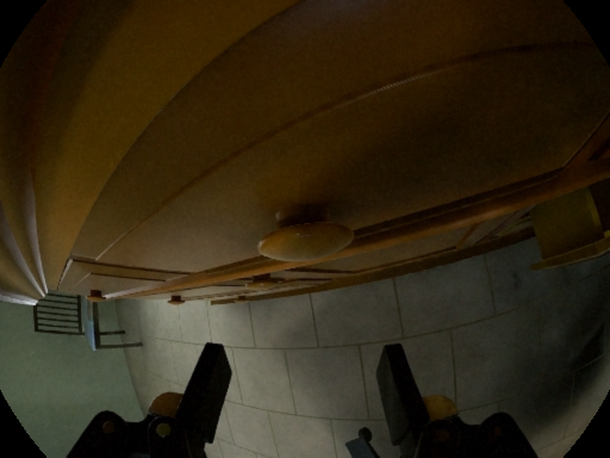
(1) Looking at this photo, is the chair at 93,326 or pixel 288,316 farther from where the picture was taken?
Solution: My answer is the chair at 93,326.
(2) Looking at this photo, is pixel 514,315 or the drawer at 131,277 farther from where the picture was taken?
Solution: My answer is pixel 514,315.
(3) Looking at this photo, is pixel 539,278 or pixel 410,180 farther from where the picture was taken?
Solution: My answer is pixel 539,278.
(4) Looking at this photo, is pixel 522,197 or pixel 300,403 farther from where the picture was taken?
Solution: My answer is pixel 300,403.
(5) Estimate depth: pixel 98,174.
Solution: I'd estimate 6.2 cm.
